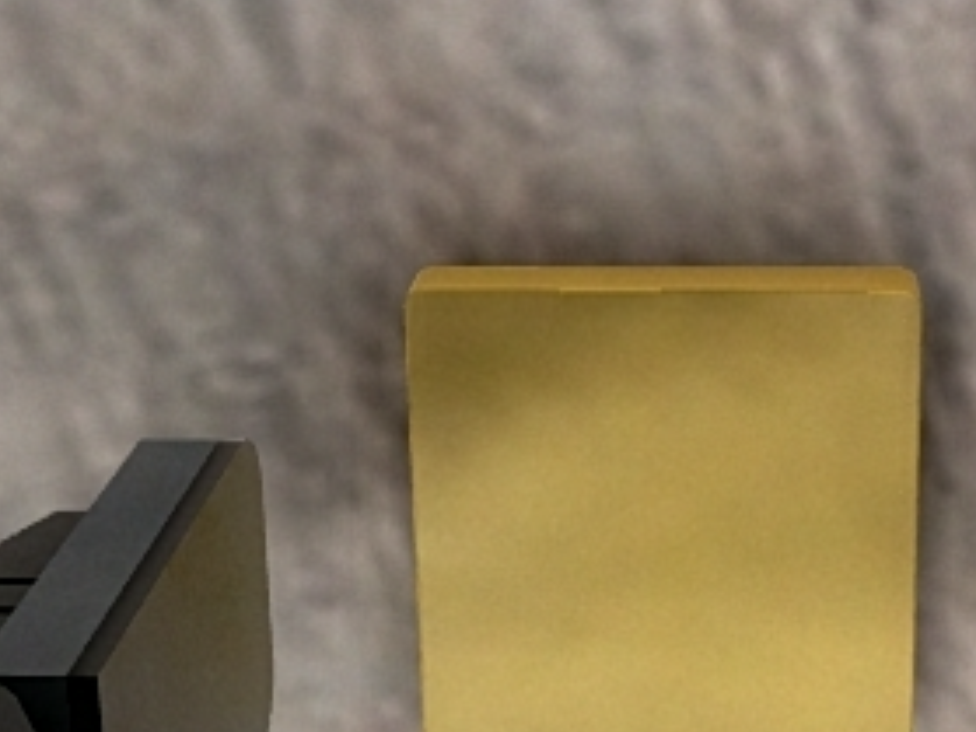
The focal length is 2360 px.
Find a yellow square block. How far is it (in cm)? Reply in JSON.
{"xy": [694, 418], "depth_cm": 16.5}
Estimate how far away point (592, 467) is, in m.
0.166
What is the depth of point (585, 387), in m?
0.164
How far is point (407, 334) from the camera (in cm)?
16.3
